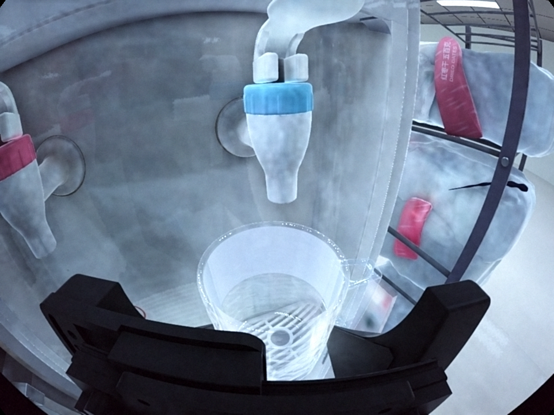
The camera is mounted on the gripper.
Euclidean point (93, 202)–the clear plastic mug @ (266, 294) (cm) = 12.3
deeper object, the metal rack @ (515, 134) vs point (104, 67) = metal rack @ (515, 134)
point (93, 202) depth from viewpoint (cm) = 9.9
